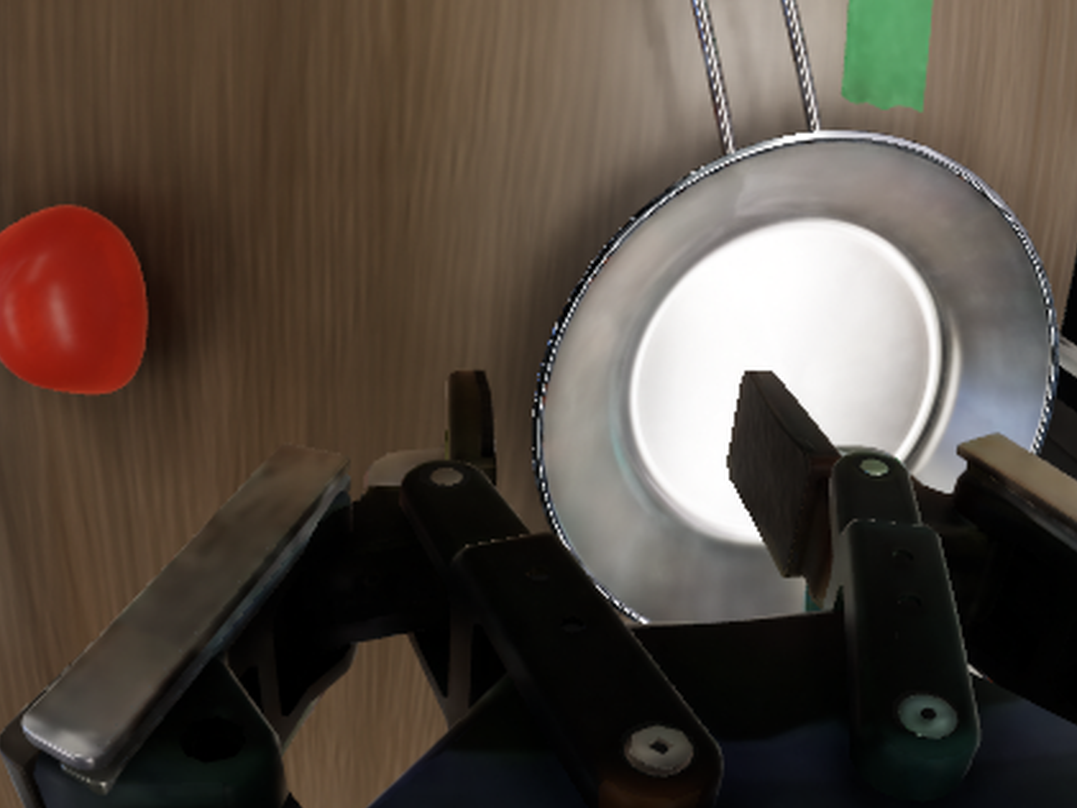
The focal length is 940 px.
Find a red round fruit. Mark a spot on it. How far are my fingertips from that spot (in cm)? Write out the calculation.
Where the fingertips would meet: at (610, 412), depth ≈ 17.0 cm
Red round fruit: at (72, 295), depth ≈ 19.5 cm
Forward = object depth − fingertip depth = 19.5 − 17.0 = 2.5 cm
Right of the fingertips ≈ -11.1 cm
Down from the fingertips ≈ -2.1 cm
Total distance = √(forward² + right² + down²) = √(2.5² + (-11.1)² + (-2.1)²) = 11.6 cm
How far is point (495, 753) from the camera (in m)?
0.078
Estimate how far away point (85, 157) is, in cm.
22.1
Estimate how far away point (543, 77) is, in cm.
20.9
